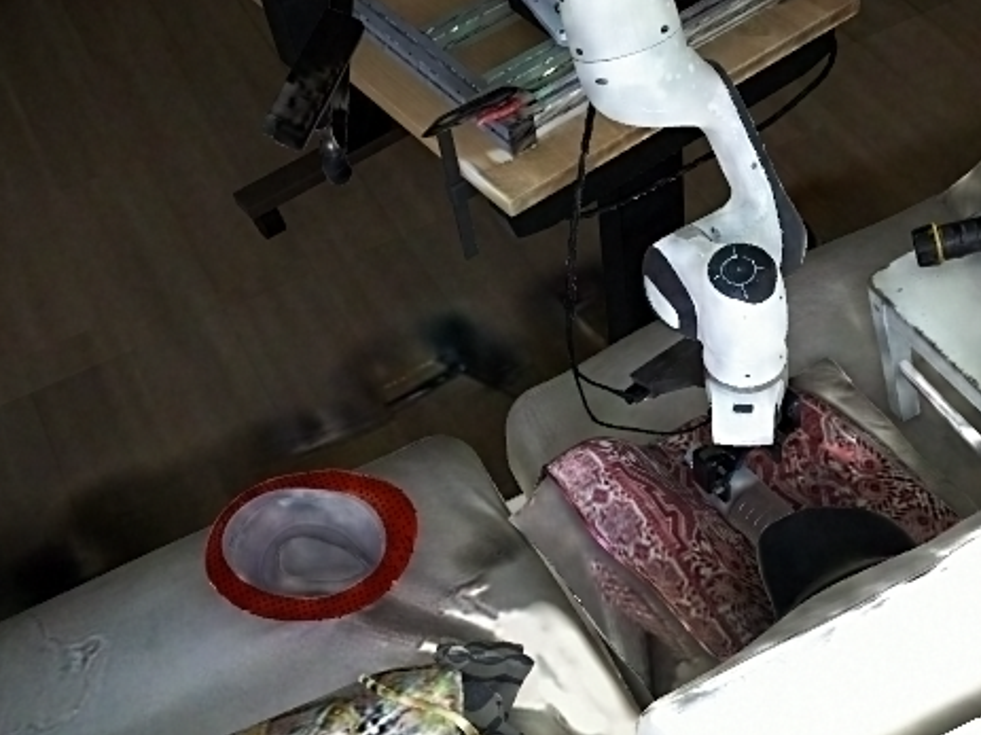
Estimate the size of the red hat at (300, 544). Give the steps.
Actual span ≈ 25.8 cm
Edge pixels: (206, 544), (414, 544)
Span in pixels = 414 - 206 = 208 px
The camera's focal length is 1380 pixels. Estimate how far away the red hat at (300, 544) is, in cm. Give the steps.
Depth = focal length × actual span / span in pixels = 1380 × 25.8 / 208 = 171.2 cm
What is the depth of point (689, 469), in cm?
171.1
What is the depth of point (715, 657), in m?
1.482
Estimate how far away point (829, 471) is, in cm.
168.2
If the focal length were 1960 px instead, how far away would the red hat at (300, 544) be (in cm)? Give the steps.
Depth = focal length × actual span / span in pixels = 1960 × 25.8 / 208 = 243.1 cm
